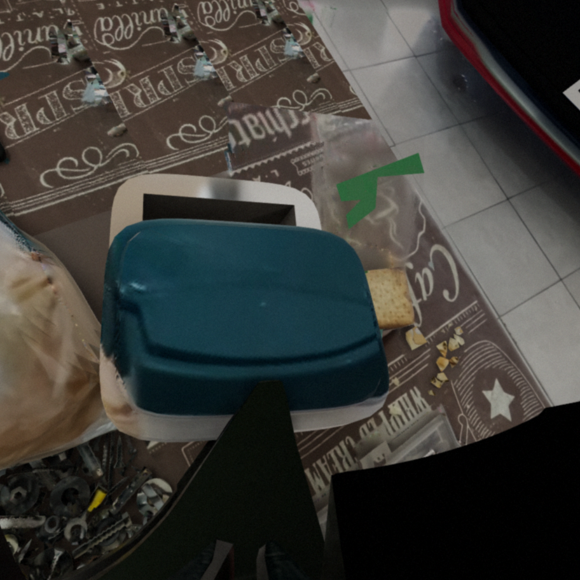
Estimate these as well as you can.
1. Could you check which is nearer to the camera, pixel (x=270, y=499) or pixel (x=191, y=562)?
In this photo, of pixel (x=270, y=499) and pixel (x=191, y=562), the one closer to the camera is pixel (x=191, y=562).
2. Can you tell how far pixel (x=278, y=438) is from the camera (cm)?
Measured from the camera, pixel (x=278, y=438) is 19.0 cm away.
3. i need the depth for pixel (x=135, y=216)
Answer in cm.
In camera coordinates, pixel (x=135, y=216) has a depth of 26.8 cm.
